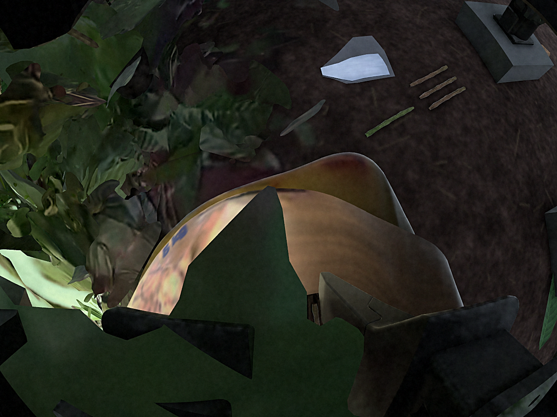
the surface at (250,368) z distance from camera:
3 centimeters
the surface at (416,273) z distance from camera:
14 centimeters
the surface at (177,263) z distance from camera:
18 centimeters
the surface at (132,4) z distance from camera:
20 centimeters
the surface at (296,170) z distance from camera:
25 centimeters
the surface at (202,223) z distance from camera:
20 centimeters
